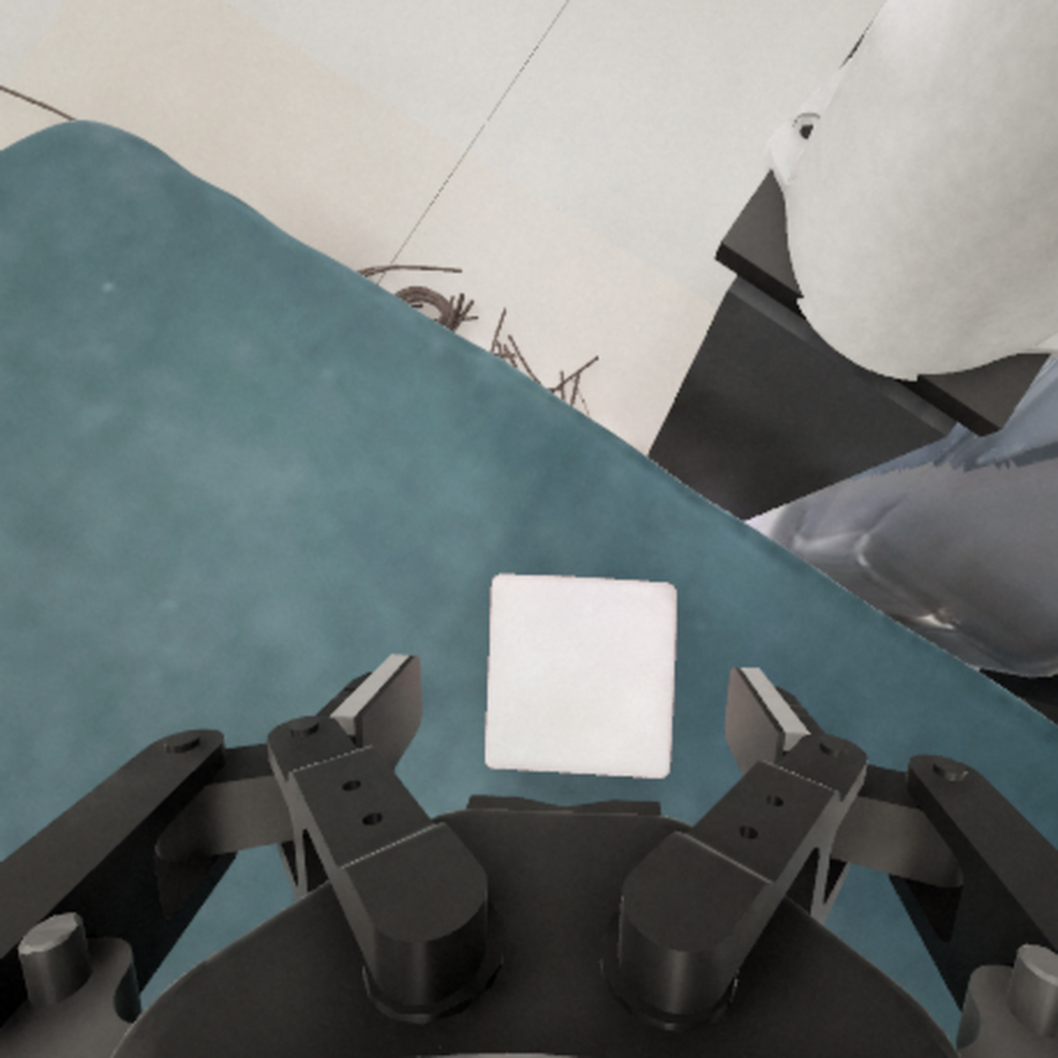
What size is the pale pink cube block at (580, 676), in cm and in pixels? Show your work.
Actual span ≈ 7.3 cm
Endpoints: (576, 773), (585, 577)
Span in the image = √((585 − 576)² + (773 − 577)²) = 196 px
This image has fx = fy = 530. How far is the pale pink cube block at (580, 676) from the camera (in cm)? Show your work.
Distance from the camera = focal length × actual span / span in the image = 530 × 7.3 / 196 = 19.7 cm
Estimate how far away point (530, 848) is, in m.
0.074
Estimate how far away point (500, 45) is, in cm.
105.0
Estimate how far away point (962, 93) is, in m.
0.169
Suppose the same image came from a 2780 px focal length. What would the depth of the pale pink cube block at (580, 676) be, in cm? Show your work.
Distance from the camera = focal length × actual span / span in the image = 2780 × 7.3 / 196 = 103.5 cm
